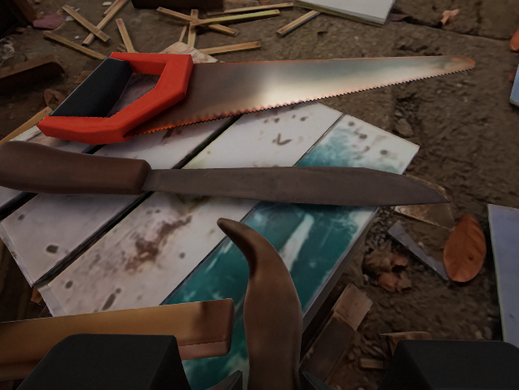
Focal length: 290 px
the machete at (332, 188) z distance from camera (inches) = 9.0
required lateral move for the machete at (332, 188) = right
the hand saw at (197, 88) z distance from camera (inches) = 12.3
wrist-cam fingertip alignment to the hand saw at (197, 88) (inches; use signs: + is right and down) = [-3.0, -5.5]
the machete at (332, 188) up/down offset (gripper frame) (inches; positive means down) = -2.5
